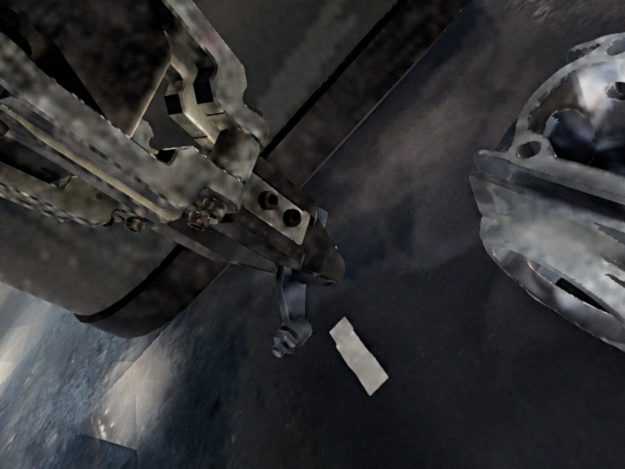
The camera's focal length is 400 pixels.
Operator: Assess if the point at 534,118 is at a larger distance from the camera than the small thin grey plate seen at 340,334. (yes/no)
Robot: No
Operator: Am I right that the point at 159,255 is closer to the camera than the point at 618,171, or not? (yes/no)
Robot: No
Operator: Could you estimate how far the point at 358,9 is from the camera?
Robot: 296 mm
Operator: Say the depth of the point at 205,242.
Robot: 134 mm
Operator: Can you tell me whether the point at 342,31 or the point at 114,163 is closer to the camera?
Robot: The point at 114,163
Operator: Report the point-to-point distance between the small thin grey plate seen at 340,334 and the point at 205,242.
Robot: 184 mm
